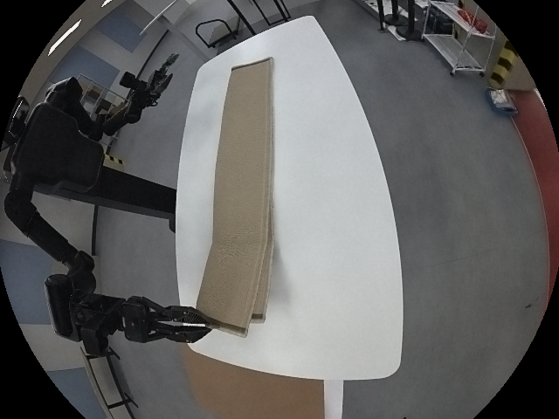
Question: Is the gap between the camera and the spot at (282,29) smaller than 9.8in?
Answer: No.

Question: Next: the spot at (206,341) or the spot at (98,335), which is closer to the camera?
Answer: The spot at (98,335).

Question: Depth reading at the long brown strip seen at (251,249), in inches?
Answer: 16.4in.

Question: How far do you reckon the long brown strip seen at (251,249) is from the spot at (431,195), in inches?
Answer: 43.2in.

